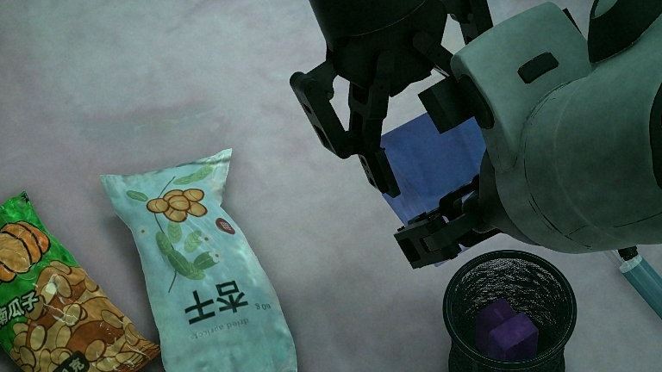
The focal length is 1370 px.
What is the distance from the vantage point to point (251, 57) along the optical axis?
1189 mm

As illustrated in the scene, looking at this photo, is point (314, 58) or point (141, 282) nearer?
point (141, 282)

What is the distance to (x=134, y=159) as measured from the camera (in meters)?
1.141

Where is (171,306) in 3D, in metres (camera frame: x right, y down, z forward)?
(-0.120, 0.090, 1.024)

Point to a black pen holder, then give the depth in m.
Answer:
(465,348), 0.920 m

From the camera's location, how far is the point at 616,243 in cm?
67.0

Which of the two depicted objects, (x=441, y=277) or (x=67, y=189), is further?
(x=67, y=189)

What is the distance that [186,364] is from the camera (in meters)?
1.012

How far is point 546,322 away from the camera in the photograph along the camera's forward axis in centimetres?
100.7

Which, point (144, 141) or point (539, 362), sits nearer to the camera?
point (539, 362)

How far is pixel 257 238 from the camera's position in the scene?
42.93 inches

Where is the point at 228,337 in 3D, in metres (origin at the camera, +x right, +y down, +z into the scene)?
(-0.076, 0.113, 1.020)

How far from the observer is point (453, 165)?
2.870 feet

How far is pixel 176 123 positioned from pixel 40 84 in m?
0.132

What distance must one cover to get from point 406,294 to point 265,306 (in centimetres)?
11.0

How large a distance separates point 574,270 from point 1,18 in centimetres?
56.2

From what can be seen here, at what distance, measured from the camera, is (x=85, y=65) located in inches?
47.24

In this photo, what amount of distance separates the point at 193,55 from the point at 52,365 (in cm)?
31.8
